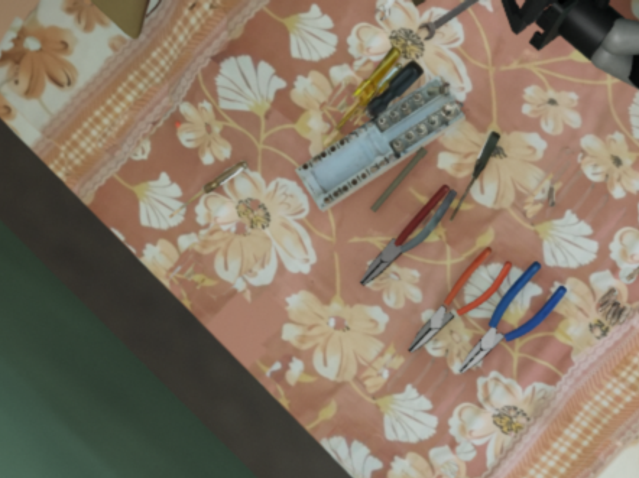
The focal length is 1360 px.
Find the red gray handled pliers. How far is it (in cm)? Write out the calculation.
Location: (373, 269)
Edge pixels: (365, 284), (454, 190)
Span in pixels = √((454 − 365)² + (284 − 190)²) = 129 px
Real span ≈ 15.4 cm
Depth = focal length × real span / span in pixels = 1360 × 15.4 / 129 = 162.4 cm
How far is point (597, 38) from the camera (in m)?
1.406
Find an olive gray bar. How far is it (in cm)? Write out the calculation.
Location: (402, 175)
Edge pixels: (371, 210), (424, 149)
Span in pixels = √((424 − 371)² + (210 − 149)²) = 81 px
Real span ≈ 9.7 cm
Depth = focal length × real span / span in pixels = 1360 × 9.7 / 81 = 162.9 cm
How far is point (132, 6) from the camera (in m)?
1.666
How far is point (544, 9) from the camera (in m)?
1.421
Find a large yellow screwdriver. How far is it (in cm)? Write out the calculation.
Location: (369, 88)
Edge pixels: (325, 145), (397, 49)
Span in pixels = √((397 − 325)² + (145 − 49)²) = 120 px
Real span ≈ 14.5 cm
Depth = focal length × real span / span in pixels = 1360 × 14.5 / 120 = 164.3 cm
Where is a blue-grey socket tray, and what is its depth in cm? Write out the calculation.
Location: (334, 178)
Edge pixels: (308, 191), (452, 96)
Span in pixels = √((452 − 308)² + (191 − 96)²) = 173 px
Real span ≈ 20.7 cm
Depth = focal length × real span / span in pixels = 1360 × 20.7 / 173 = 162.7 cm
